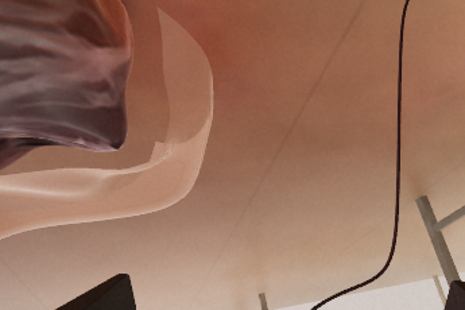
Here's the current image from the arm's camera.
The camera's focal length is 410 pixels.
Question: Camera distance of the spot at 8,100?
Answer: 16.0 inches.

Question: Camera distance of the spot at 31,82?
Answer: 16.3 inches.

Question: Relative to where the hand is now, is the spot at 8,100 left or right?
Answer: Left.

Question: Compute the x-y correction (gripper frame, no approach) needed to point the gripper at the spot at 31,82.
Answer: Left: 10.4 inches; down: 0.8 inches.

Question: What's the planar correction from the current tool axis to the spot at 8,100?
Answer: Left: 11.1 inches; down: 1.3 inches.

